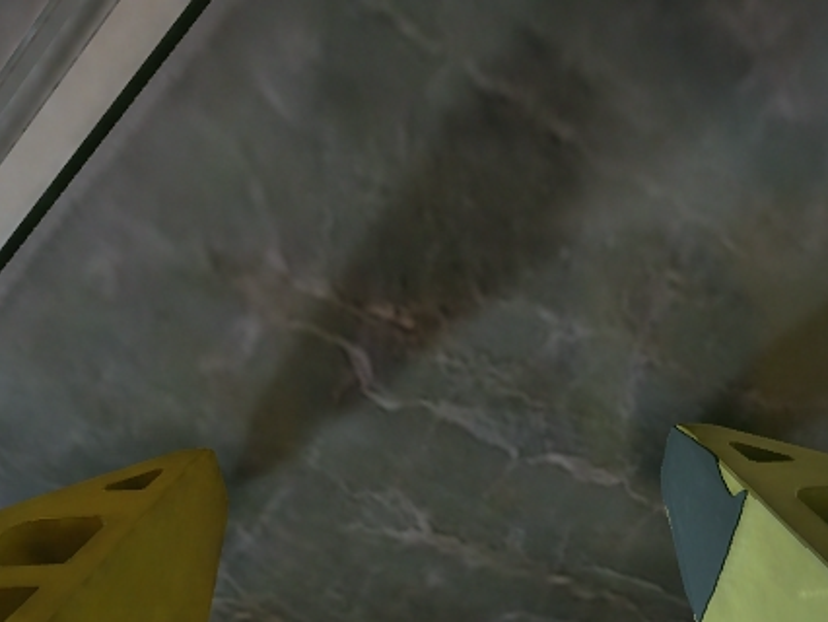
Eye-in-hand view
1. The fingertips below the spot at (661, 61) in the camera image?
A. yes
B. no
A.
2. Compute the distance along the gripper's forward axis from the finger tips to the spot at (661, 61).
12 mm
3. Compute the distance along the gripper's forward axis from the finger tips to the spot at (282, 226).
8 mm
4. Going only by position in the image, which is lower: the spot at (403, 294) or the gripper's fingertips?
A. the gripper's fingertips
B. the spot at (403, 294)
A.
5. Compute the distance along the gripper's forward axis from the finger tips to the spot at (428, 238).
8 mm
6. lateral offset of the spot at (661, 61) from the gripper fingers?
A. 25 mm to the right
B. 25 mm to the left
A.
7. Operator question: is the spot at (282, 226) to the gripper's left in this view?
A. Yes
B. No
A.
